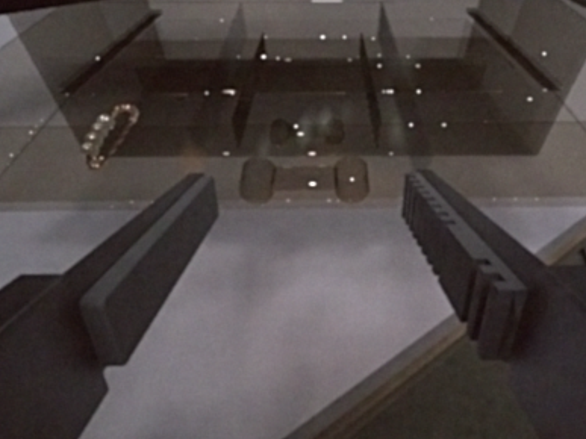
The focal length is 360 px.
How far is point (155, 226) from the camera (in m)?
0.07
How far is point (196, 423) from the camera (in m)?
0.10
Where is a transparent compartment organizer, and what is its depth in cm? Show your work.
Pixel: (479, 73)
Opposite edges: (42, 64), (575, 61)
Apparent size = sqrt((575 - 42)^2 + (64 - 61)^2) = 533 px
True size ≈ 21.3 cm
Depth = focal length * true size / apparent size = 360 * 21.3 / 533 = 14.4 cm
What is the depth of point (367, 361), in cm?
11.1
